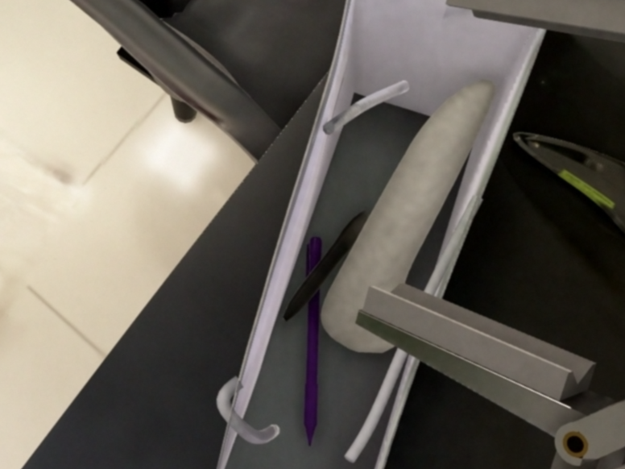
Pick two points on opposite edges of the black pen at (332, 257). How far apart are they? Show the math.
True size ≈ 9.6 cm
Edges: (285, 321), (367, 212)
Apparent size = √((367 - 285)² + (321 - 212)²) = 136 px
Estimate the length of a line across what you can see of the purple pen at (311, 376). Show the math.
True size ≈ 10.0 cm
Edges: (309, 446), (314, 295)
Apparent size = √((314 - 309)² + (446 - 295)²) = 151 px
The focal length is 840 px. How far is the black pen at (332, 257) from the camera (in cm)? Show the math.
Depth = focal length × true size / apparent size = 840 × 9.6 / 136 = 59.3 cm
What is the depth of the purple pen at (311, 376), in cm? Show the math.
Depth = focal length × true size / apparent size = 840 × 10.0 / 151 = 55.6 cm
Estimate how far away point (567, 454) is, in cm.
19.8
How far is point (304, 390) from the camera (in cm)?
56.8
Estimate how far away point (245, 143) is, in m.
0.804
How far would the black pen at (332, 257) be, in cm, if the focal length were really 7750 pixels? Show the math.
Depth = focal length × true size / apparent size = 7750 × 9.6 / 136 = 547.1 cm
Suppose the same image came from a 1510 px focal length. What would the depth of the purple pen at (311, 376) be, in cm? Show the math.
Depth = focal length × true size / apparent size = 1510 × 10.0 / 151 = 100.0 cm
